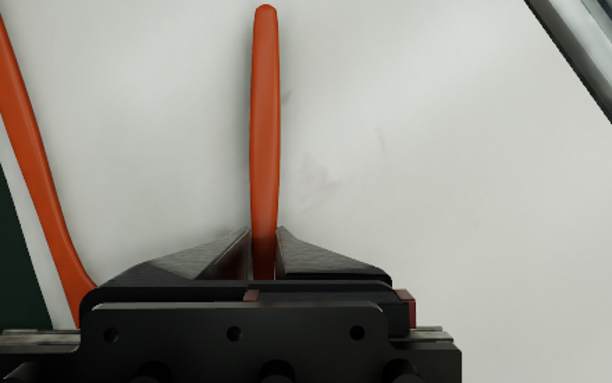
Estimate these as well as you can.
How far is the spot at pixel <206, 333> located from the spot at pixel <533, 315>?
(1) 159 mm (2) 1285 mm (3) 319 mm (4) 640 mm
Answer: (1) 159 mm
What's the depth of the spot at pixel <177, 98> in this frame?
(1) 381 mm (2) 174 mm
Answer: (2) 174 mm
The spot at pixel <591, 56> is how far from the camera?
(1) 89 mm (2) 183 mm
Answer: (2) 183 mm
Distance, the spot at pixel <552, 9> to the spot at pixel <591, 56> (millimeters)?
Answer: 24 mm
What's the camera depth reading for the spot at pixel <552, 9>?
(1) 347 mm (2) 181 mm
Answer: (2) 181 mm
